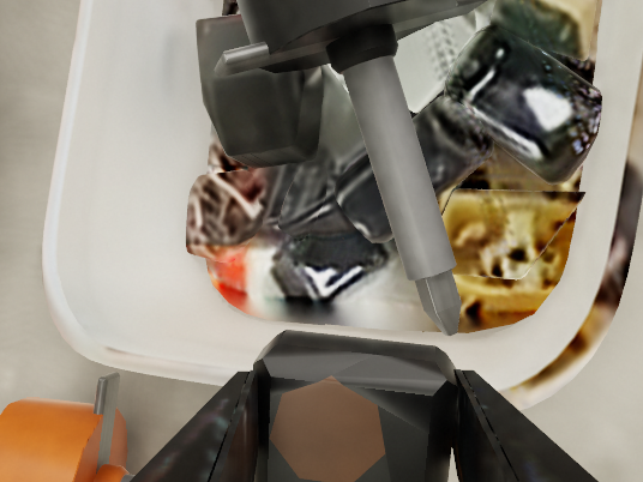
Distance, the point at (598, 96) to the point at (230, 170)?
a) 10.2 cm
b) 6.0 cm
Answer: a
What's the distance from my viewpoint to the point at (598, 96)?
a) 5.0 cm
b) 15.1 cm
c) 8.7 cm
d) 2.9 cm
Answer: b
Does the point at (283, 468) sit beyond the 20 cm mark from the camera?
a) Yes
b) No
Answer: b
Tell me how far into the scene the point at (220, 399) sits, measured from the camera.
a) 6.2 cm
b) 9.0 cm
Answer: a
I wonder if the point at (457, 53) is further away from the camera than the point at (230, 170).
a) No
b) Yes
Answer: a
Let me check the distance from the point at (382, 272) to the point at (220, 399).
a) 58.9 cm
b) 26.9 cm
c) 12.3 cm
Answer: c
